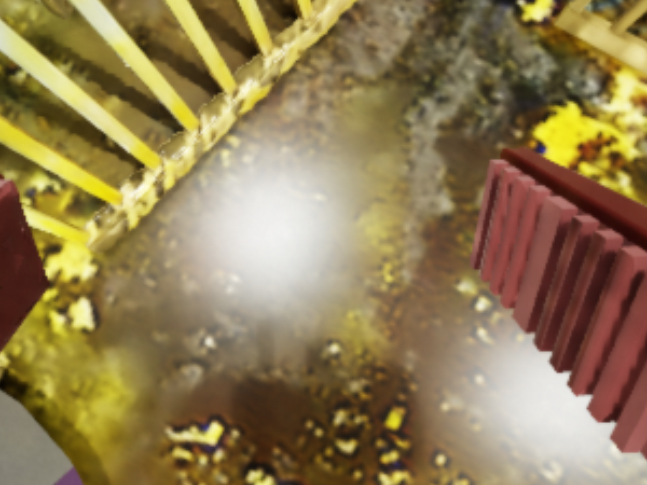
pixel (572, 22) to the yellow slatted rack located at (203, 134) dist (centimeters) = 42.8
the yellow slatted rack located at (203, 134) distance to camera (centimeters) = 47.3
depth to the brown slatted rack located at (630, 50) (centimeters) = 53.2
